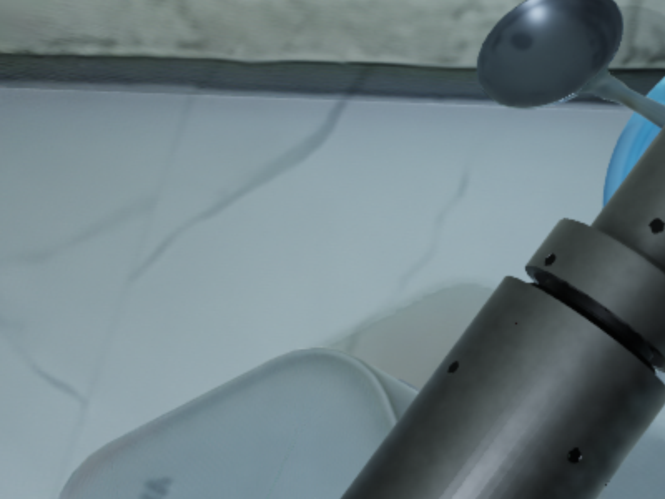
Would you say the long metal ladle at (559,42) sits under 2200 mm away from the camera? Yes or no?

yes

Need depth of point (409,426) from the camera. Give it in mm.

~402 mm

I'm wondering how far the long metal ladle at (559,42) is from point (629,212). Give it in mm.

~566 mm

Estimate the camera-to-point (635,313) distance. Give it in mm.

~387 mm

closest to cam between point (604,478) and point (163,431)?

point (604,478)

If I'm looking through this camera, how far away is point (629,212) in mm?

~407 mm

